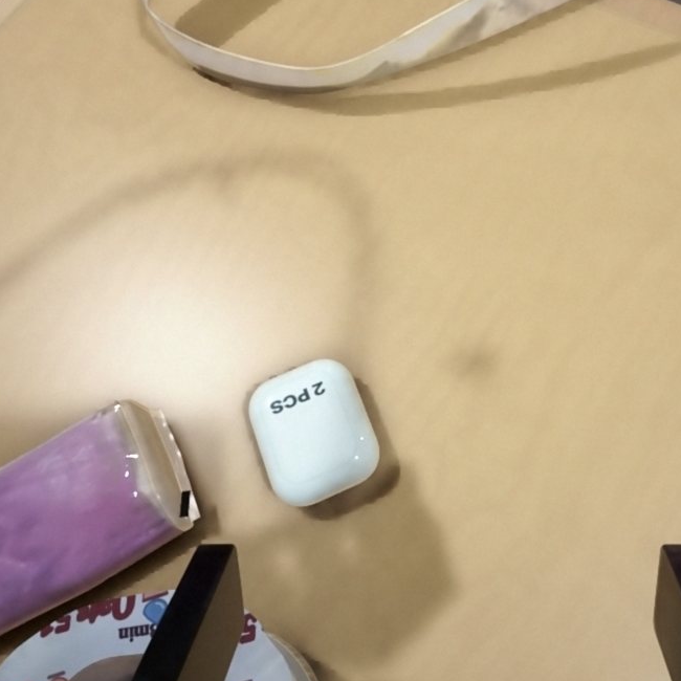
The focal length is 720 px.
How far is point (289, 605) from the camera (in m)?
0.277
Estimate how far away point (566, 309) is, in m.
0.315
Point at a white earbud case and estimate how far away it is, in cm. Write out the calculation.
Pixel: (322, 422)
Opposite edges: (288, 371), (336, 493)
Span in pixels = sqrt((336 - 288)^2 + (493 - 371)^2) = 131 px
Physical span ≈ 5.2 cm
Distance = focal length * physical span / span in pixels = 720 * 5.2 / 131 = 28.6 cm
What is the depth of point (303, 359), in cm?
31.4
